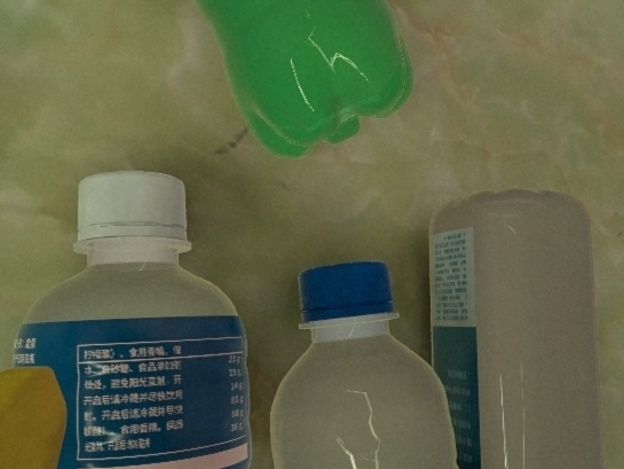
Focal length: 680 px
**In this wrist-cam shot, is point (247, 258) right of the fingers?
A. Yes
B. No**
B.

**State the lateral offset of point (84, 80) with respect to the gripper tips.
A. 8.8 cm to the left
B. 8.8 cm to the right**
A.

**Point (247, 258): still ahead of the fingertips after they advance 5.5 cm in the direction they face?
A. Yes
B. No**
A.

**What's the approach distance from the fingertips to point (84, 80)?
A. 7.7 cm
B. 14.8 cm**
B.

